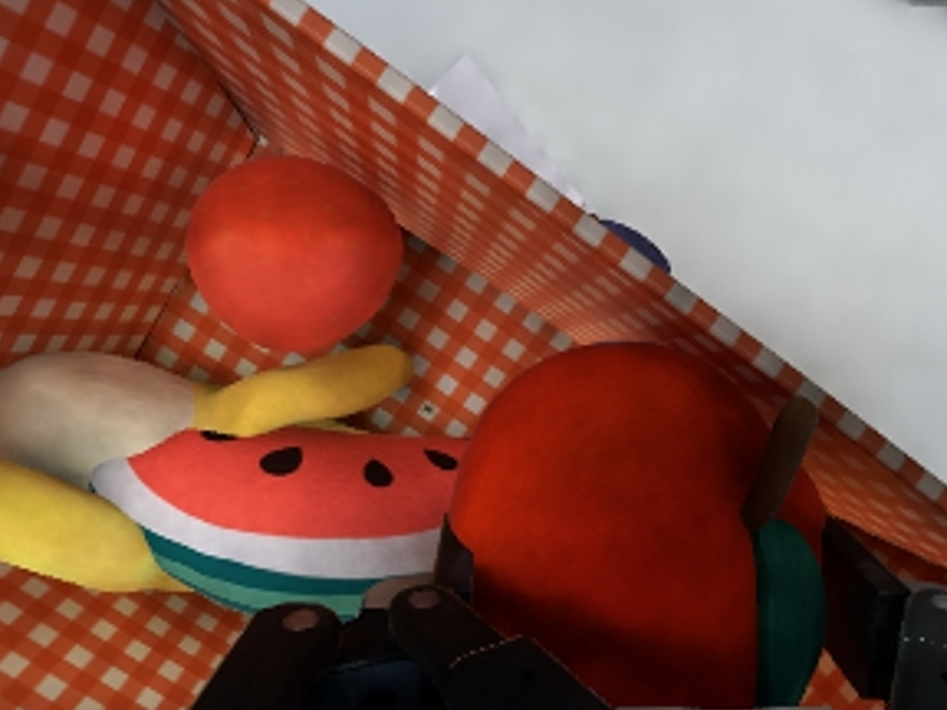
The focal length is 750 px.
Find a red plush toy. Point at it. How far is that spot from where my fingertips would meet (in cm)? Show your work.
Where the fingertips would meet: at (628, 537), depth ≈ 17.3 cm
Red plush toy: at (314, 274), depth ≈ 17.4 cm
Ahead = object depth - fingertip depth = 17.4 - 17.3 = 0.1 cm
Right of the fingertips ≈ -7.3 cm
Down from the fingertips ≈ -6.1 cm
Distance = sqrt(ahead^2 + right^2 + down^2) = sqrt(0.1^2 + (-7.3)^2 + (-6.1)^2) = 9.5 cm
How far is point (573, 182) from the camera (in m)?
0.229
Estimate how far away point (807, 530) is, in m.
0.147
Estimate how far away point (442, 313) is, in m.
0.233
